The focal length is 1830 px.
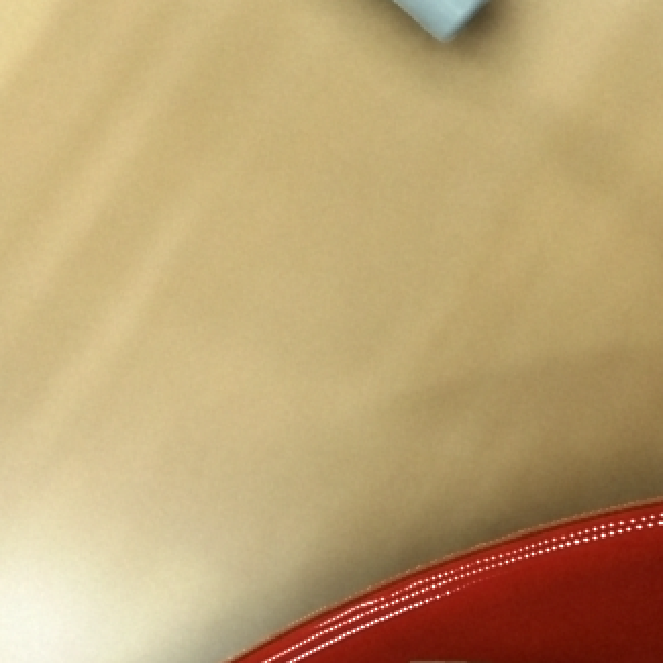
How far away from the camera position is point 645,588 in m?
0.174

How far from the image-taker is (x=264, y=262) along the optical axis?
197 mm

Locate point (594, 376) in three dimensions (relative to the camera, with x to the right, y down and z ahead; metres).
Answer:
(0.028, 0.005, 0.197)

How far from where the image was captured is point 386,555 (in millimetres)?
201

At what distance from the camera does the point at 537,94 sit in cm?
19.3

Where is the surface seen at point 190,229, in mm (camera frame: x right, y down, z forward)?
(-15, -11, 197)

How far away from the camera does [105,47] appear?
0.195 meters

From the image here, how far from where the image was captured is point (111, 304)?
0.198 meters

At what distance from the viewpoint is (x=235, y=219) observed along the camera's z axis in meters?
0.197

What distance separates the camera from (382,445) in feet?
0.653

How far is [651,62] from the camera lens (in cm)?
19.2

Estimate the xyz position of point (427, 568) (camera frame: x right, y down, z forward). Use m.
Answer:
(0.009, 0.022, 0.174)
